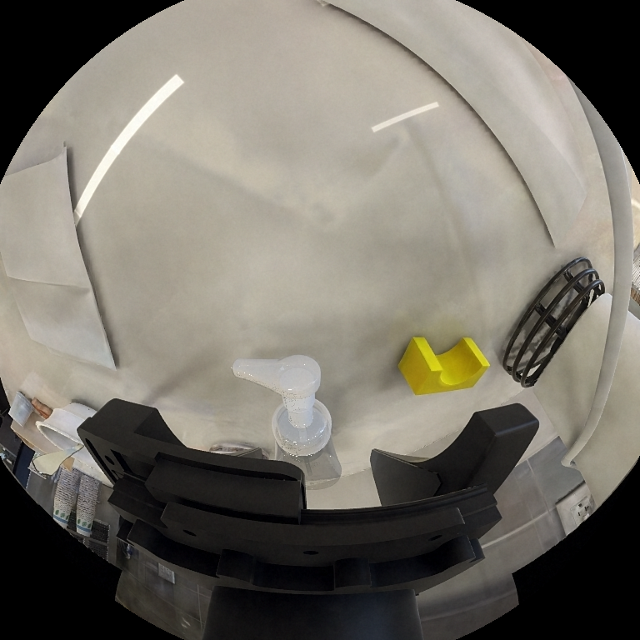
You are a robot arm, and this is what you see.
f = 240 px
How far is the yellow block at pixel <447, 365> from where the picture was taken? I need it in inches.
6.6
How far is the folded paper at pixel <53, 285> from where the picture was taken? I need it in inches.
3.5
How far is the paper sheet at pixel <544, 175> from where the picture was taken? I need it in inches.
3.4
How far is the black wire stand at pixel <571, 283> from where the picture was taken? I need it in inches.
4.9
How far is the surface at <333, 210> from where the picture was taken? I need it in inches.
4.0
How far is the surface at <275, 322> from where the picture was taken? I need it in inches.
5.4
